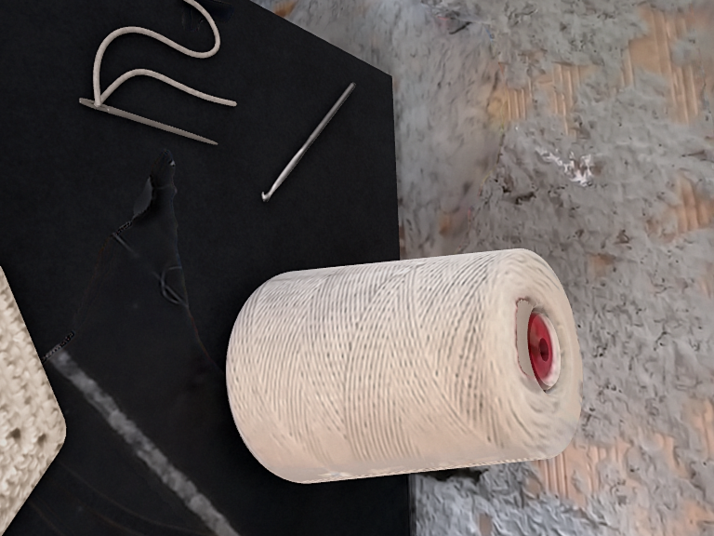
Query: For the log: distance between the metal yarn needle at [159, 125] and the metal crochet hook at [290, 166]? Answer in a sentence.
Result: The Euclidean distance from the metal yarn needle at [159, 125] to the metal crochet hook at [290, 166] measures 0.099 m.
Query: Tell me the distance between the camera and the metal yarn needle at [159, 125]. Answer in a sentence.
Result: The camera sees the metal yarn needle at [159, 125] at a depth of 0.353 m.
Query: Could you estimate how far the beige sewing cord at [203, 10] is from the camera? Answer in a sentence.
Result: The camera sees the beige sewing cord at [203, 10] at a depth of 0.391 m.
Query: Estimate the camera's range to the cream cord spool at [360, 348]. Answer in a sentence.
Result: The camera is separated from the cream cord spool at [360, 348] by 0.296 m.
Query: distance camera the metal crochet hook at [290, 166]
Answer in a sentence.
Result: The distance from the camera to the metal crochet hook at [290, 166] is 0.427 m.
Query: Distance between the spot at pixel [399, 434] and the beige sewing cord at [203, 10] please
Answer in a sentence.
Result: Going straight from the spot at pixel [399, 434] to the beige sewing cord at [203, 10] covers 0.279 m.
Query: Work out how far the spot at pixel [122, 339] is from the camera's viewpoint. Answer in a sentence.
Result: The spot at pixel [122, 339] has a depth from the camera of 0.319 m.
